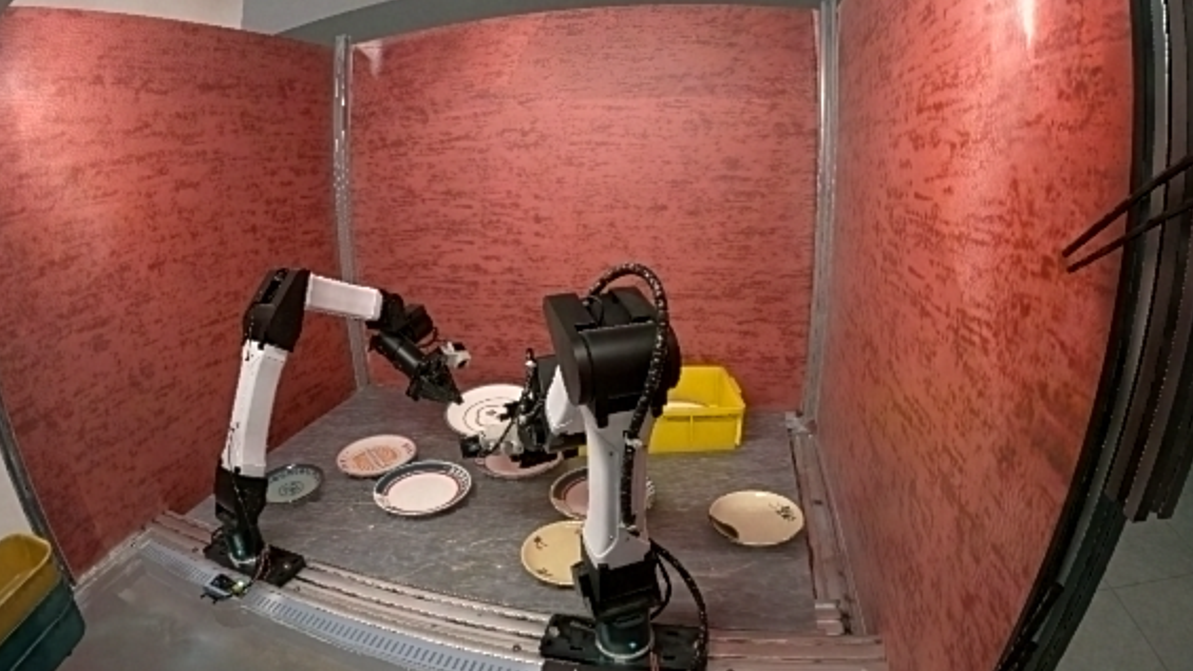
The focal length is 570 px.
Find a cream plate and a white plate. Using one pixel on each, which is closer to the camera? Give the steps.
Cream plate: at (769, 513), depth ≈ 89.8 cm
White plate: at (389, 454), depth ≈ 103.9 cm
Comparison: 89.8 < 103.9
Closer to the camera: cream plate
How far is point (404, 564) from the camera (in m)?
0.737
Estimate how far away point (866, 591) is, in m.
0.719
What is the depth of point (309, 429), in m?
1.127
